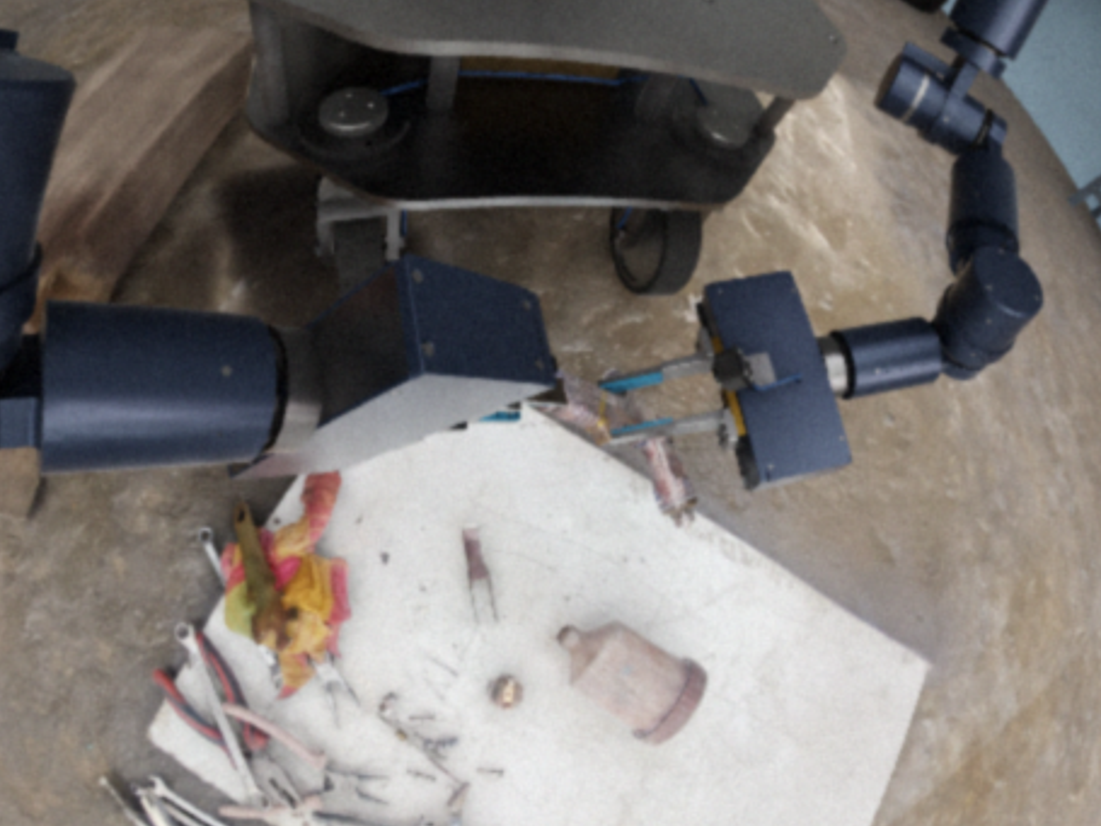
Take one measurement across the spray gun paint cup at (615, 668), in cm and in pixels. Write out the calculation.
True size ≈ 8.0 cm
Edge pixels: (594, 704), (638, 632)
Size in the image = sqrt((638 - 594)^2 + (704 - 632)^2) = 84 px
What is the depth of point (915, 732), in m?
0.66
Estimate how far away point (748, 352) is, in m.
0.40
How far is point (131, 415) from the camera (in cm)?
13.6
